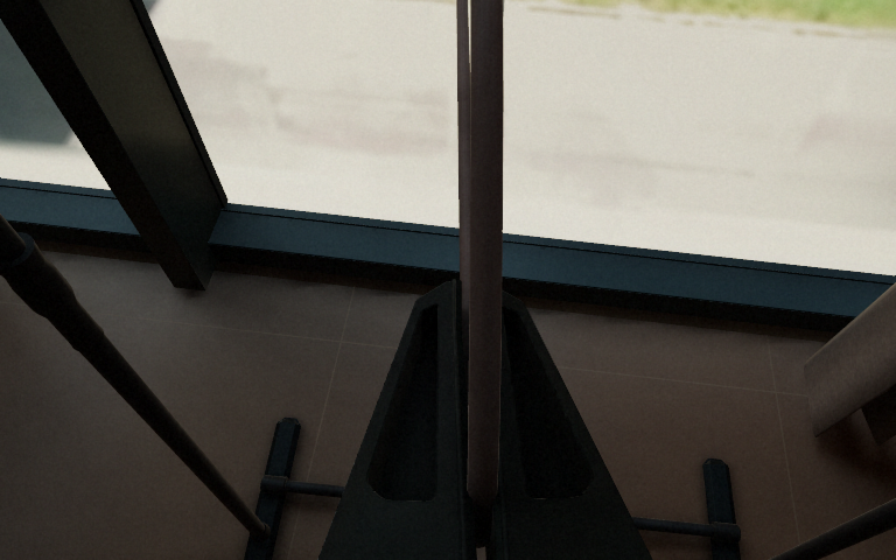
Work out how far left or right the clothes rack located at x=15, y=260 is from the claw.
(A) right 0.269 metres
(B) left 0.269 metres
(B) left 0.269 metres
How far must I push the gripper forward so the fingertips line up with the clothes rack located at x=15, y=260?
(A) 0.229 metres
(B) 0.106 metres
(A) 0.229 metres
